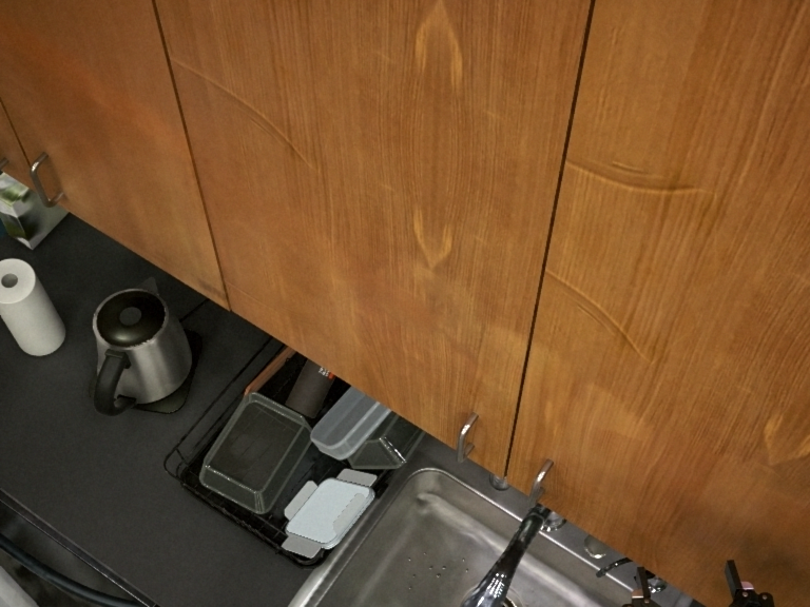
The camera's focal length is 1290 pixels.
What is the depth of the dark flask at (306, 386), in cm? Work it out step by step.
Real span: about 5.6 cm
Opposite edges: (296, 381), (325, 396)
Apparent span = sqrt((325 - 296)^2 + (396 - 381)^2) = 33 px
Distance from the camera = focal length * real span / apparent span = 1290 * 5.6 / 33 = 218.9 cm
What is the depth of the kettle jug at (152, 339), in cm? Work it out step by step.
Real span: about 15.2 cm
Opposite edges: (98, 358), (183, 329)
Apparent span = sqrt((183 - 98)^2 + (358 - 329)^2) = 90 px
Distance from the camera = focal length * real span / apparent span = 1290 * 15.2 / 90 = 217.9 cm
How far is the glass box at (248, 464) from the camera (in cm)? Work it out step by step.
Real span: about 17.8 cm
Opposite edges: (228, 498), (284, 406)
Apparent span = sqrt((284 - 228)^2 + (498 - 406)^2) = 108 px
Distance from the camera = focal length * real span / apparent span = 1290 * 17.8 / 108 = 212.6 cm
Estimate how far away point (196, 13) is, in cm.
123.6
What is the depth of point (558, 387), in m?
1.39
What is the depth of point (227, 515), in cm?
216.5
